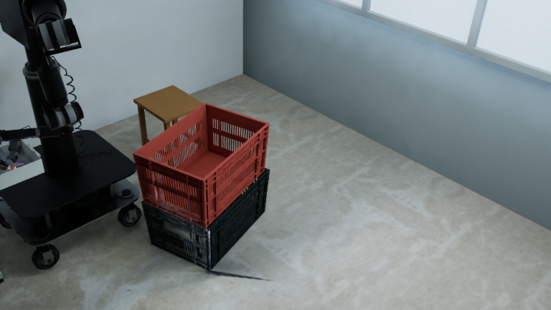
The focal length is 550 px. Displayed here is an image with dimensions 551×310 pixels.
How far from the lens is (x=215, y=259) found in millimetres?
2863

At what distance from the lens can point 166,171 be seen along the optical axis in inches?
101.94

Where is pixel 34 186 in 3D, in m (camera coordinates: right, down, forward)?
(-1.196, 0.155, 2.741)

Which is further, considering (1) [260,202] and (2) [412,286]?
(1) [260,202]

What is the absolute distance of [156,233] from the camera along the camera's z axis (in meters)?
2.935

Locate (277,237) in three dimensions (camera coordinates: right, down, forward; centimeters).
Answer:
(1.0, 46.2, 307.3)

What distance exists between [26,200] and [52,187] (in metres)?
0.137

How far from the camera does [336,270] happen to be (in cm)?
288.5

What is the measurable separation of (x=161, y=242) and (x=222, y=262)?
34.7 cm

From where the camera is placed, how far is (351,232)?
312.8 centimetres

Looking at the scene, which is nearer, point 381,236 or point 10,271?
point 10,271

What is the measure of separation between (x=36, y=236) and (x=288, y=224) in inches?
52.21

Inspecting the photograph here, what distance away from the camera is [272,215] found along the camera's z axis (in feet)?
10.593

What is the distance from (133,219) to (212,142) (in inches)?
24.12

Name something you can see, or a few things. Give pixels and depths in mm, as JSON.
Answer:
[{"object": "wooden stool", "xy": [169, 105], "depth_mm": 3337}, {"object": "red crate", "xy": [201, 176], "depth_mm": 3012}, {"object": "black crate", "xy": [184, 232], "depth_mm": 2786}]

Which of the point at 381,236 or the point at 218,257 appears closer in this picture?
the point at 218,257

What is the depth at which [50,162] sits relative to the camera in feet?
9.102

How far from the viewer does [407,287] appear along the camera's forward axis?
2.803 m
